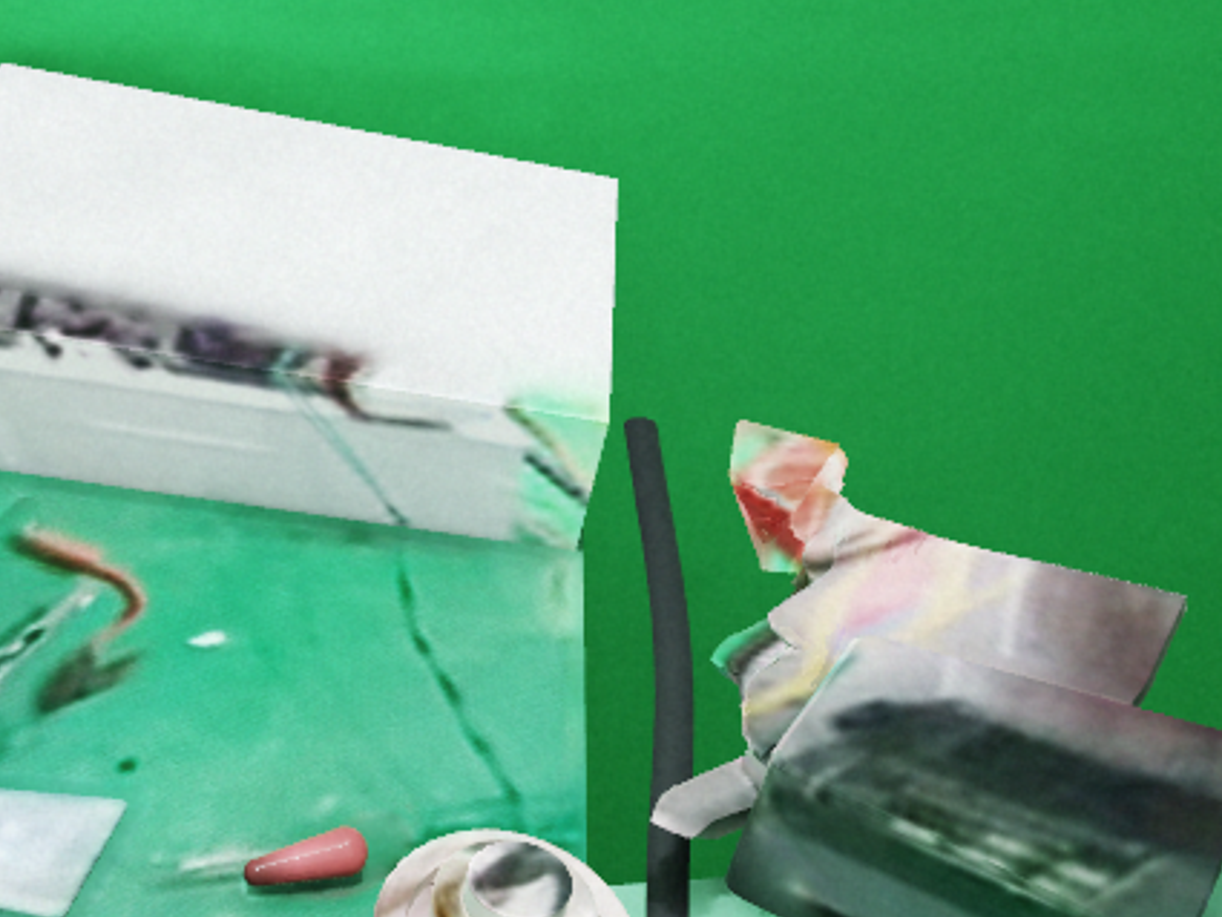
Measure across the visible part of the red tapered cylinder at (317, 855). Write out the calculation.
Real size ~ 3.3 cm
Opposite edges: (247, 863), (367, 850)
Apparent size = sqrt((367 - 247)**2 + (863 - 850)**2) = 121 px
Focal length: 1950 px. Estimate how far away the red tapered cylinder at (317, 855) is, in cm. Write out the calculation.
Distance from the camera = focal length * real size / apparent size = 1950 * 3.3 / 121 = 53.2 cm
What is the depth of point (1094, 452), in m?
1.034
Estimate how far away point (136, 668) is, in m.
0.597
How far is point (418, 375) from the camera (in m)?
0.638
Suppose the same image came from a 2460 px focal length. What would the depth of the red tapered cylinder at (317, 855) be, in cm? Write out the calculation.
Distance from the camera = focal length * real size / apparent size = 2460 * 3.3 / 121 = 67.1 cm
